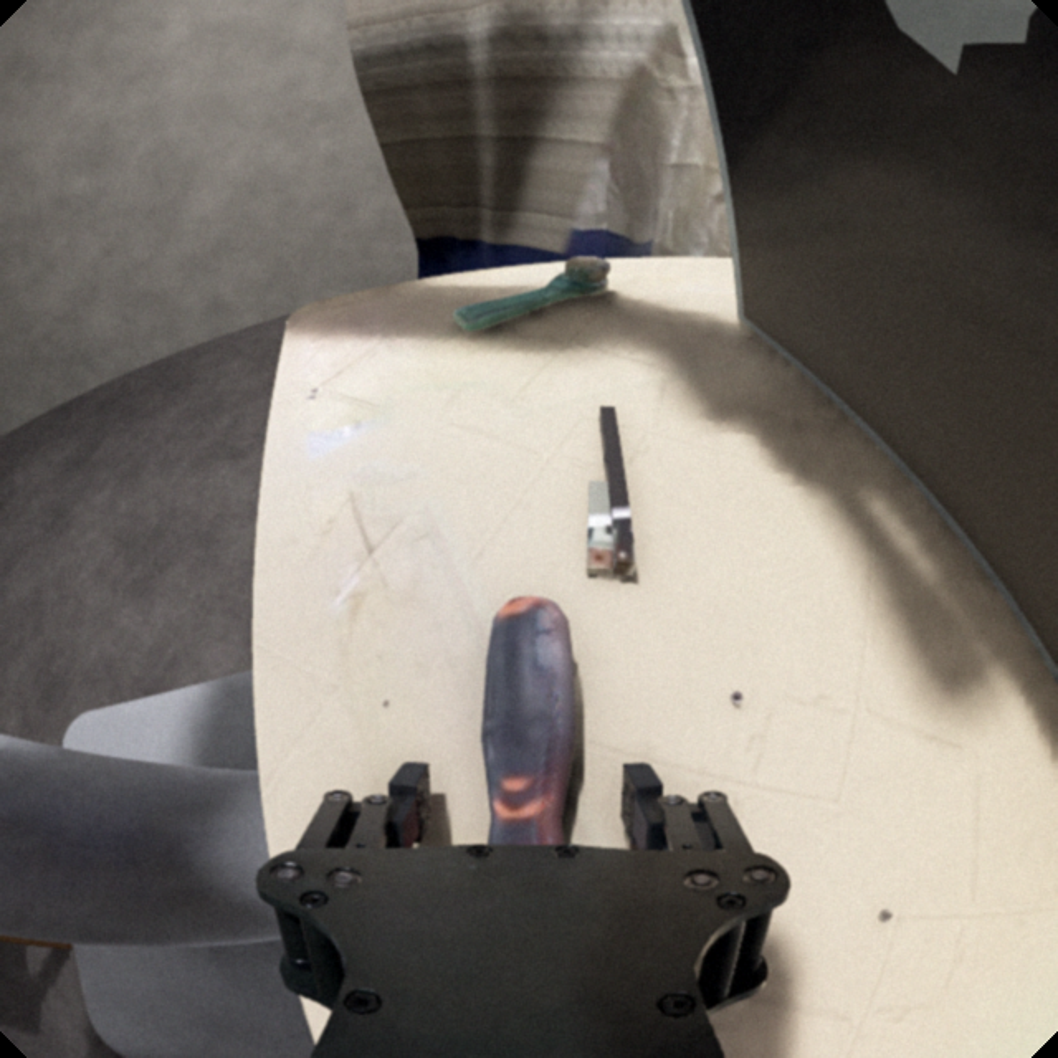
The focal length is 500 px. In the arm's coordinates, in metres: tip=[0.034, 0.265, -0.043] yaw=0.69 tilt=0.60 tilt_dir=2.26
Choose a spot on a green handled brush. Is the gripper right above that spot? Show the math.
Green handled brush: pixel (478, 318)
Where the gripper would land: (526, 803)
Offset right in the image ≈ -0.032 m
Offset up in the image ≈ 0.286 m
Image right, in the arm's axes = (cos(yaw), sin(yaw)) = (cos(0.69), sin(0.69)) = (0.771, 0.637)
Image up, in the arm's axes = (-sin(yaw), cos(yaw)) = (-0.637, 0.771)
Move = offset right × image right + offset up × image up = -0.032 × (0.771, 0.637) + 0.286 × (-0.637, 0.771) = (-0.207, 0.200) m
Goal = tip + move = (0.034, 0.265) + (-0.207, 0.200) = (-0.173, 0.465) m
Distance to move = √((-0.207)² + 0.200²) = 0.288 m
Lined up (within 0.02 m)? 0.288 ≥ 0.02, so no
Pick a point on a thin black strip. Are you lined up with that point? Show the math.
Thin black strip: pixel (610, 554)
Where the gripper would land: (526, 803)
Offset right in the image ≈ 0.034 m
Offset up in the image ≈ 0.094 m
Image right, in the arm's axes = (cos(yaw), sin(yaw)) = (cos(0.69), sin(0.69)) = (0.771, 0.637)
Image up, in the arm's axes = (-sin(yaw), cos(yaw)) = (-0.637, 0.771)
Move = offset right × image right + offset up × image up = 0.034 × (0.771, 0.637) + 0.094 × (-0.637, 0.771) = (-0.034, 0.094) m
Goal = tip + move = (0.034, 0.265) + (-0.034, 0.094) = (0.000, 0.359) m
Distance to move = √((-0.034)² + 0.094²) = 0.100 m
Lined up (within 0.02 m)? 0.100 ≥ 0.02, so no
